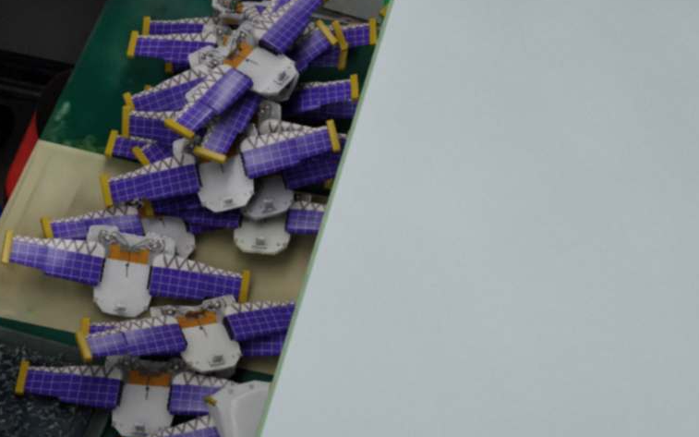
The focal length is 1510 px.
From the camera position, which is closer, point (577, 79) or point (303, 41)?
point (577, 79)

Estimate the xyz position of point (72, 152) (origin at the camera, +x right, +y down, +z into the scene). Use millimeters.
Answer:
(-361, -85, 1963)

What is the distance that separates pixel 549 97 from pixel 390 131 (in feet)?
0.576

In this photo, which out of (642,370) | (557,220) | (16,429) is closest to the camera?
(642,370)

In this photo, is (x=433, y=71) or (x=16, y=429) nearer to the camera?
(x=433, y=71)

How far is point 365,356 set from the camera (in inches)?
53.14

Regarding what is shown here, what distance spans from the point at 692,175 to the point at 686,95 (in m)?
0.110

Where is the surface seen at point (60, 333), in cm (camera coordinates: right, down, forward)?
(-34.2, 13.5, 178.4)

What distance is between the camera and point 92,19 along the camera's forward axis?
2.587 meters

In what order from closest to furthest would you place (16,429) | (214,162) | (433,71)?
(433,71)
(16,429)
(214,162)

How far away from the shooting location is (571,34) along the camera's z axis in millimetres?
1629

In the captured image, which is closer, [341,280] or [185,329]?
[341,280]

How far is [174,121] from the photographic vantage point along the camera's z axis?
70.40 inches

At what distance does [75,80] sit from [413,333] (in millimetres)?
854

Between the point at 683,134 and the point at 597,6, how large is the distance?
19.8cm

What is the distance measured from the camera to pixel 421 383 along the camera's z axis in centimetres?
133.5

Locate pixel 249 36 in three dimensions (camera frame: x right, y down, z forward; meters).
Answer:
(-0.125, -0.228, 1.897)

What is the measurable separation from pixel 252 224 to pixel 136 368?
24.3 centimetres

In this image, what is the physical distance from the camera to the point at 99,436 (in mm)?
1682

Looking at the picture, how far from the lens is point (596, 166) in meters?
1.510

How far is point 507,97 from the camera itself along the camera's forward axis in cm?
156.4

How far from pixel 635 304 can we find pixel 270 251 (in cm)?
55.9

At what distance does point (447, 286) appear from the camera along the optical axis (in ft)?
4.607
